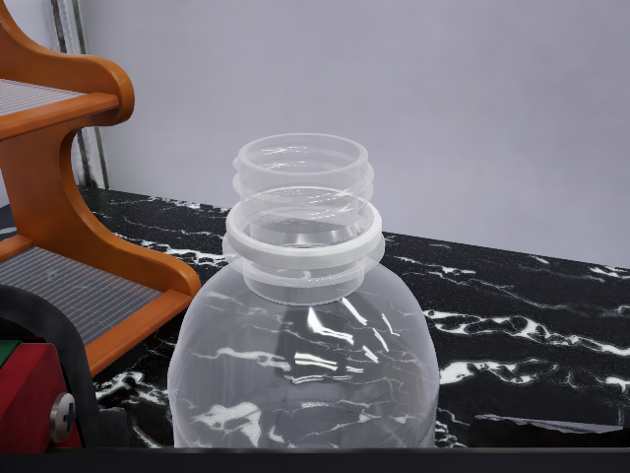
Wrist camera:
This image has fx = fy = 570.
**Quick one: the clear bottle seen at <302, 362> or the spot at <619, 53>, which is farther out from the camera?**
spot at <619, 53>

**Which lies at a shorter distance from the camera: the spot at <7, 216> or the spot at <603, 283>?**
spot at <603, 283>

**Looking at this photo, is the spot at <458, 312> or the spot at <11, 120> farther from where the picture was taken?**
spot at <458, 312>

**How far off is the spot at <193, 68> from whoever took this picture, in centimetres?**
59.4

**Checking: how far is the spot at <125, 136> from my camera right now, in centimetres?**
66.2

**What's the 3D distance the spot at <125, 136> to the clear bottle seen at <302, 362>, in centimetres?**
61.7

